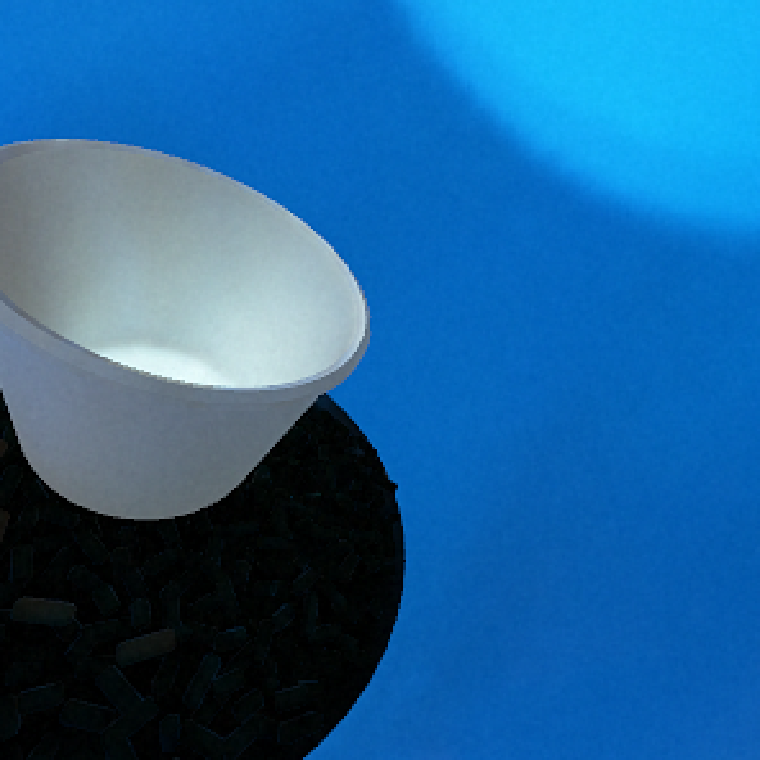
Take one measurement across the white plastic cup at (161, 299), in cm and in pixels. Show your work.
Actual span ≈ 8.9 cm
Edges: (94, 141), (240, 482)
Span in pixels = sqrt((240 - 94)^2 + (482 - 141)^2) = 371 px
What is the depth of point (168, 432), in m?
0.079
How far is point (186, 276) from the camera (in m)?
0.138
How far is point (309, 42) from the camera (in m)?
0.127
